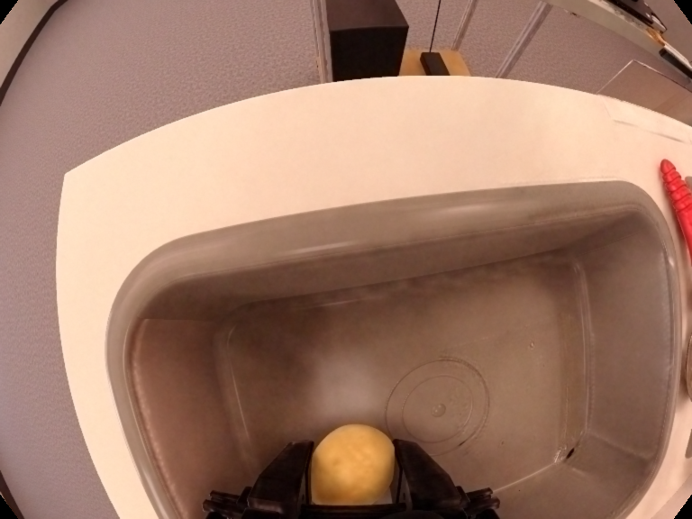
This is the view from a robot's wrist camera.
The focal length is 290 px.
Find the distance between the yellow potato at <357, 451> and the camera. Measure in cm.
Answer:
9.4 cm
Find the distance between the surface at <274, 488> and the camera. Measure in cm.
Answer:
7.0 cm
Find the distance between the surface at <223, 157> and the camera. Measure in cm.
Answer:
8.2 cm
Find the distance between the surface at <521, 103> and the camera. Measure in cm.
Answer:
8.4 cm
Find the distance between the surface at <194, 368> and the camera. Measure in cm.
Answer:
10.7 cm
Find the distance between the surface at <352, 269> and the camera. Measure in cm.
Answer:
9.1 cm
